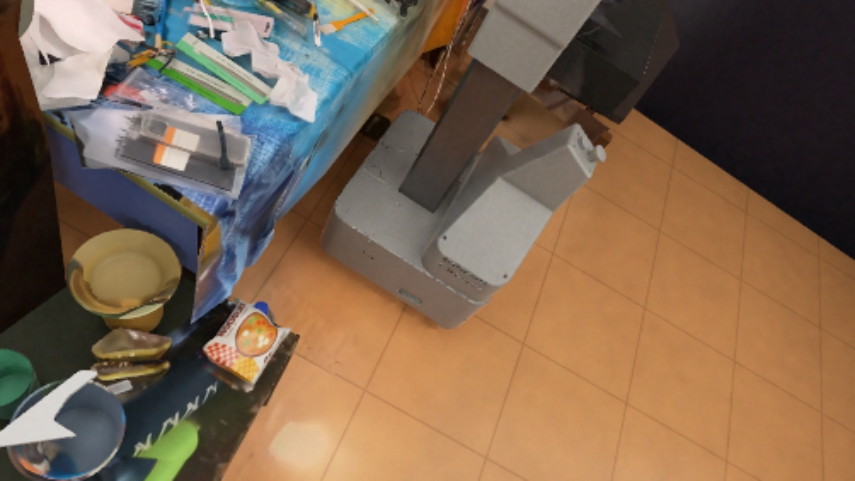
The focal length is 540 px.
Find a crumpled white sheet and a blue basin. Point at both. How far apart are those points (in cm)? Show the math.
Crumpled white sheet: pixel (293, 89), depth ≈ 88.1 cm
Blue basin: pixel (70, 418), depth ≈ 85.5 cm
Difference in the image plane ≈ 63.7 cm
Depth difference = 88.1 - 85.5 = 2.6 cm
Distance = √(difference in the image plane² + depth difference²) = √(63.7² + 2.6²) = 63.8 cm
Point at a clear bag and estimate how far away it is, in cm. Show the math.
Pixel: (143, 144)
Opposite edges: (69, 121), (248, 161)
Apparent size = √((248 - 69)² + (161 - 121)²) = 183 px
True size ≈ 25.2 cm
Distance from the camera = focal length · true size / apparent size = 540 · 25.2 / 183 = 74.4 cm
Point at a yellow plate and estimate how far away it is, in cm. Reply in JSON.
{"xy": [133, 285], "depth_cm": 84.1}
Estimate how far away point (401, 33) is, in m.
1.126
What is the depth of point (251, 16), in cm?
93.7
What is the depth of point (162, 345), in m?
0.913
